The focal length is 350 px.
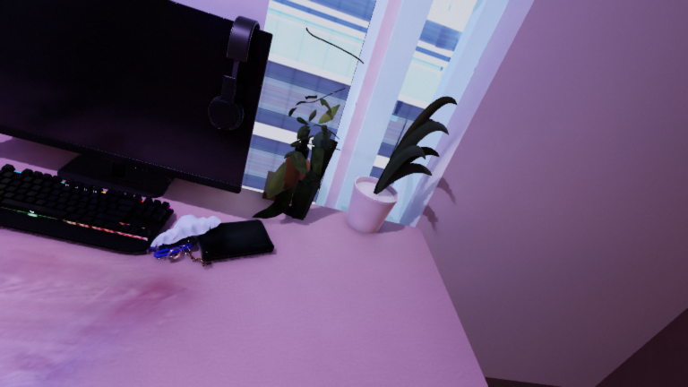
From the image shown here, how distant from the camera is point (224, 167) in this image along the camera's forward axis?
2.642 feet

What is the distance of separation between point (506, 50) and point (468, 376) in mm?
784

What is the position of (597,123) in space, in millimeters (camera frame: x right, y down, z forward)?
(739, -205, 1021)

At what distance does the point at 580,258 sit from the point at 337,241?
0.977m

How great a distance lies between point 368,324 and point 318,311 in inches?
4.46

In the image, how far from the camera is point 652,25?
889 millimetres

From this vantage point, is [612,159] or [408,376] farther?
[612,159]

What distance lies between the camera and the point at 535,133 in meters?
1.024

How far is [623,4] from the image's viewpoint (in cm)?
85.7

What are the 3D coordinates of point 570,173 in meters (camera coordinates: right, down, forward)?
(0.716, -0.064, 1.106)

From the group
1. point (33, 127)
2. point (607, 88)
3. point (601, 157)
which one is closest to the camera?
point (33, 127)

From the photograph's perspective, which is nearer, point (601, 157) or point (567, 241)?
point (601, 157)

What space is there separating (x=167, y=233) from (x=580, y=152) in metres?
1.163

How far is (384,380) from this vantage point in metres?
0.656

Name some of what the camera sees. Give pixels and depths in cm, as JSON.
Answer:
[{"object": "plant", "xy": [377, 197], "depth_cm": 101.7}, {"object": "blue keychain", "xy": [174, 245], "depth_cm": 74.6}, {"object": "white crumpled tissue", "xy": [185, 226], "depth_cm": 76.3}, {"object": "black headphones", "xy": [223, 117], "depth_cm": 71.3}, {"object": "black keyboard", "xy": [90, 222], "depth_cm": 70.7}]

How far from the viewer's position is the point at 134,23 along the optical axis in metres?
0.681

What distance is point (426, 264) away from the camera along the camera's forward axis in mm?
1011

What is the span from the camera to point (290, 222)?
0.973 meters
